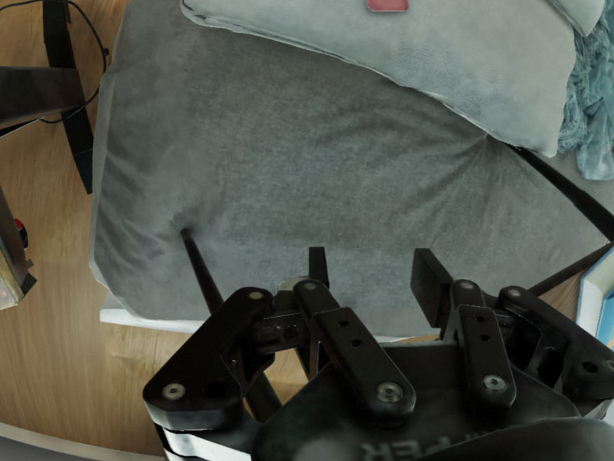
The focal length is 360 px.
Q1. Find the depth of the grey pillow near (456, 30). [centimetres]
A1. 43.6

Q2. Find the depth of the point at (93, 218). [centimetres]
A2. 73.0

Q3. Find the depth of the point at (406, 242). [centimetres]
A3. 80.1

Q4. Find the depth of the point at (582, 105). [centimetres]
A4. 69.5

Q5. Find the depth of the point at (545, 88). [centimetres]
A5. 52.3

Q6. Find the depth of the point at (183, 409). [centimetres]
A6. 6.7

